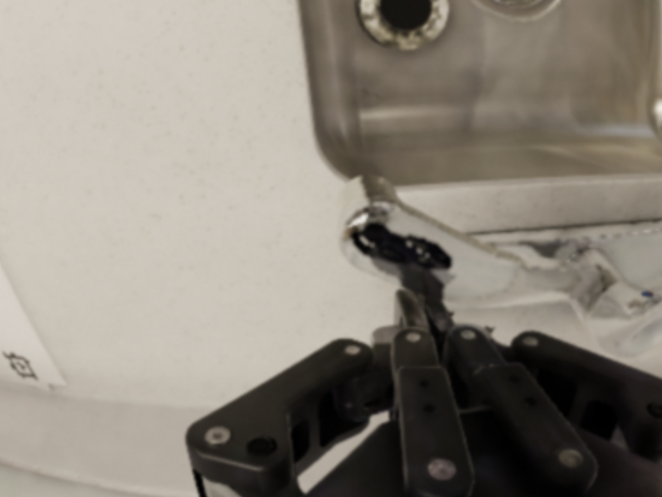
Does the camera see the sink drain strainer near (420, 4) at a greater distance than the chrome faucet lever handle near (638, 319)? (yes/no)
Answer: yes
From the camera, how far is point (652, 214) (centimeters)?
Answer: Looks like 27.7 cm.
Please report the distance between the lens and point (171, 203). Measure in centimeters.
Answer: It's 28.6 cm away.
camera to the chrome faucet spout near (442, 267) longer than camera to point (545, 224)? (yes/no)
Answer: no
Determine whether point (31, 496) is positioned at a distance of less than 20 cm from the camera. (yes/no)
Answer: no
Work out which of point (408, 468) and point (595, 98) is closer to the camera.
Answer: Point (408, 468).
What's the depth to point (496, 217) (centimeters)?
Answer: Roughly 28.4 cm.
